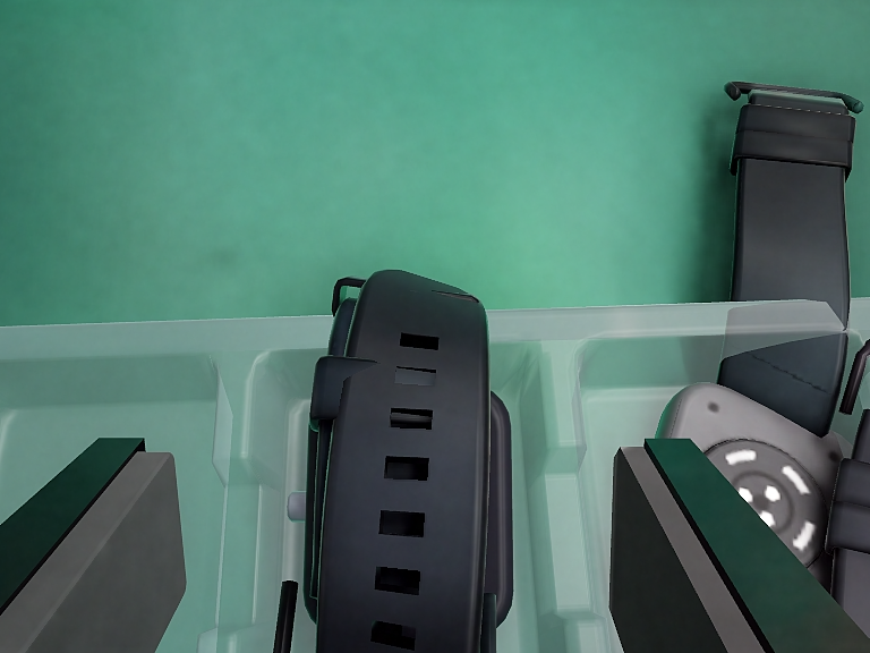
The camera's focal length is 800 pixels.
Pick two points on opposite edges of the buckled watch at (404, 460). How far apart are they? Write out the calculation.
Real size ≈ 3.6 cm
Endpoints: (307, 462), (511, 459)
Size in pixels = √((511 - 307)² + (462 - 459)²) = 204 px
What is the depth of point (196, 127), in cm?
18.9
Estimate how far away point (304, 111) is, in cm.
19.1
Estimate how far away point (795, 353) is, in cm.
14.6
